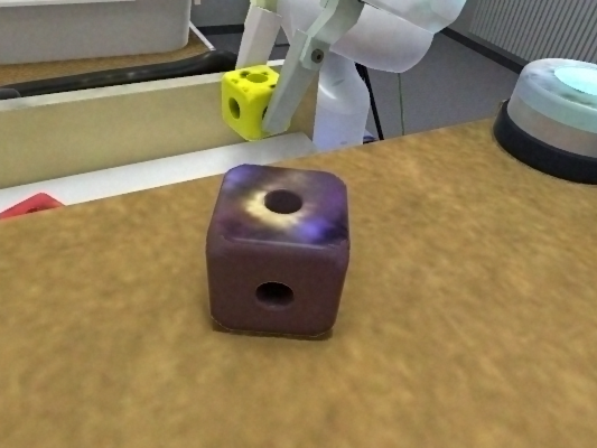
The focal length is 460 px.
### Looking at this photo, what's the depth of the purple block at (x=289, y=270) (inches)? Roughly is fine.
4 inches

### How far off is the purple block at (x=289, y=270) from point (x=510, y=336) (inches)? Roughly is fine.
3 inches

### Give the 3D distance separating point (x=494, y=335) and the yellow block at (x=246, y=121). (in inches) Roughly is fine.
8 inches

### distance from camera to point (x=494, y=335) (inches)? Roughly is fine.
5 inches

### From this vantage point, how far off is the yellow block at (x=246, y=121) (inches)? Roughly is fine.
12 inches

